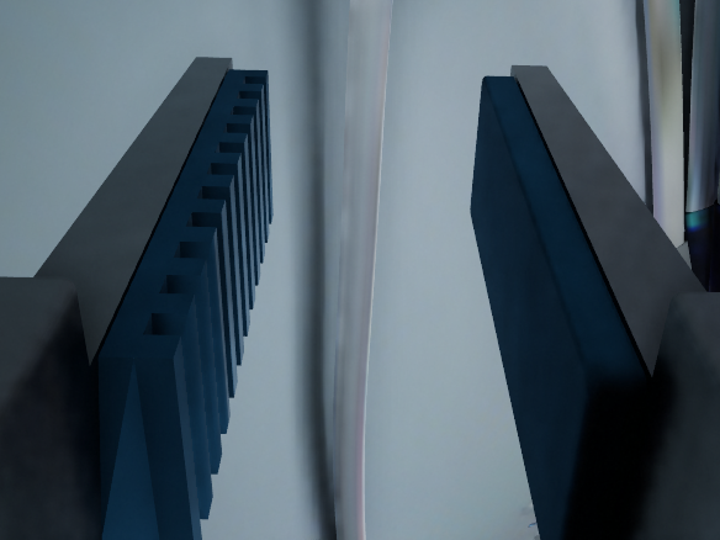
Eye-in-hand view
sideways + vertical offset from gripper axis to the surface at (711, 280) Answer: Move 8.7 cm right and 8.1 cm down.
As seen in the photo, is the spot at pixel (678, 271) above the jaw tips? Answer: No.
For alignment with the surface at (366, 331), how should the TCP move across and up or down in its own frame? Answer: The gripper should go 0.1 cm left and 6.2 cm down.
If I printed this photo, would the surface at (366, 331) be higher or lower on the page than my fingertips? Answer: In the photo, the surface at (366, 331) appears lower than the fingertips.
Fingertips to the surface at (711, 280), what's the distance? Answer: 15.7 cm from the fingertips.
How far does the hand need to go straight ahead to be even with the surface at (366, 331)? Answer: 5.3 cm.
